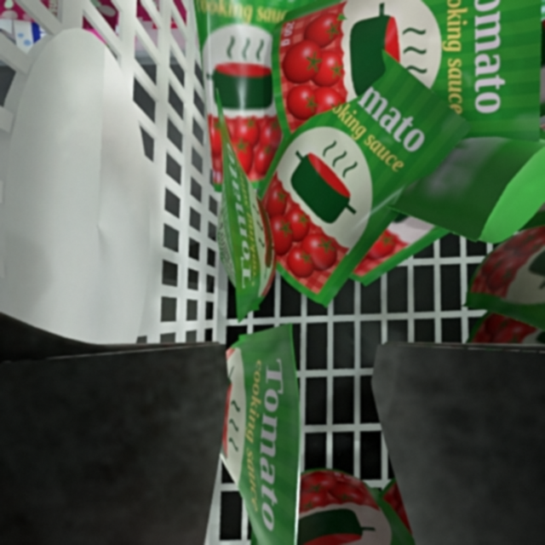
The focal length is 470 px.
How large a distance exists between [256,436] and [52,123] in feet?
0.558

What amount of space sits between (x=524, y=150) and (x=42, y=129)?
237 mm

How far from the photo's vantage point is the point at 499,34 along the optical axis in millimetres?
265

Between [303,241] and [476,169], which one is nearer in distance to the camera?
[476,169]

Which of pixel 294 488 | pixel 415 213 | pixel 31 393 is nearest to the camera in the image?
pixel 31 393

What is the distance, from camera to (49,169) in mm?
152

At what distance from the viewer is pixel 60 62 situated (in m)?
0.158

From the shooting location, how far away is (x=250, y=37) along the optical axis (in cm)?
32.2

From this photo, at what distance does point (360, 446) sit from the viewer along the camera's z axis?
1.201ft

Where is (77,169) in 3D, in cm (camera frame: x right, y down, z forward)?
(-7.0, -3.7, 16.8)

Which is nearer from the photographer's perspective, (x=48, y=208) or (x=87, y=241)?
(x=48, y=208)

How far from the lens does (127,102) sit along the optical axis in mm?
209

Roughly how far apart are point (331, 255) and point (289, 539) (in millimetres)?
177

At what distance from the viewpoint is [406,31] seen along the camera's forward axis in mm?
281

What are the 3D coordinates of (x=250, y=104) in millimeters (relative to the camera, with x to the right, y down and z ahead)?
(-16, -120, 337)

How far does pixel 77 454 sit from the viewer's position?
2.9 centimetres

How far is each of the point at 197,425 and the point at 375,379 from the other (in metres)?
0.044

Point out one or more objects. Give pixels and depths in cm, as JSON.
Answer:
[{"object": "white plastic basket", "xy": [83, 178], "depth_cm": 17.2}, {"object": "green tomato sauce pouch", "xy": [255, 268], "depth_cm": 26.3}]
